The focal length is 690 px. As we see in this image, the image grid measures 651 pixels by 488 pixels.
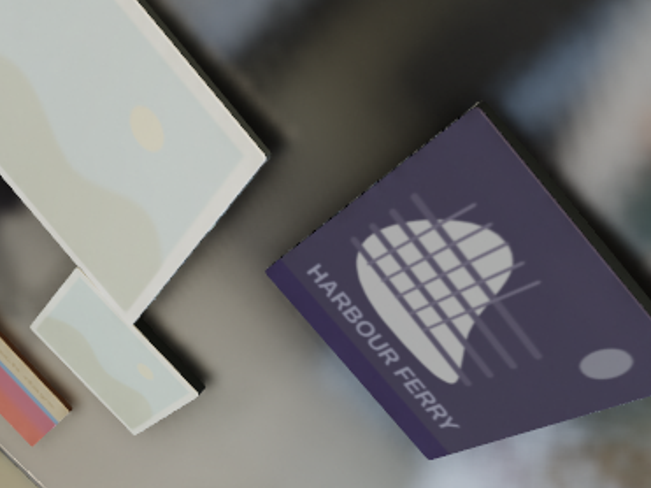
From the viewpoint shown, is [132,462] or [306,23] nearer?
[306,23]

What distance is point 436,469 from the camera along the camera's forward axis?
0.207 metres

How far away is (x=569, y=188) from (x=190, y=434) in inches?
6.92

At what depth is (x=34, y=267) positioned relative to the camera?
248 mm

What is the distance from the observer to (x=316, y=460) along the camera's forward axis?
0.231 metres

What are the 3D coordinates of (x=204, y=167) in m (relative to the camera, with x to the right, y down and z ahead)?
(-0.031, -0.019, 0.173)

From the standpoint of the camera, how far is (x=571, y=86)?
13.0 cm

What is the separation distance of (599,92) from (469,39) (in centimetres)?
2.5

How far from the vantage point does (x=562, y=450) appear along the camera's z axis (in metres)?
0.180

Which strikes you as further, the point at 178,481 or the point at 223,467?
the point at 178,481

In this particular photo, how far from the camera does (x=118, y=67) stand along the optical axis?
172 millimetres

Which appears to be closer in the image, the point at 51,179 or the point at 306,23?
the point at 306,23

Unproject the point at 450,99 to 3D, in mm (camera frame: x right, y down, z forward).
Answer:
(24, -28, 141)

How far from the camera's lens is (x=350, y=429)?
0.213m

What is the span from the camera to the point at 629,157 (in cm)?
13.3

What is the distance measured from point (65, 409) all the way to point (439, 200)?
0.211 meters

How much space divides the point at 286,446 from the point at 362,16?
0.149m

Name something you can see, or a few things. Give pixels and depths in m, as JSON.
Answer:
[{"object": "sunset gradient fridge magnet", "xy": [9, 383], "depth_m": 0.303}, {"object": "small card magnet", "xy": [128, 362], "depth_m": 0.239}, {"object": "landscape picture magnet", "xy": [118, 78], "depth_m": 0.174}, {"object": "dark purple magnet", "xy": [450, 246], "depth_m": 0.154}]
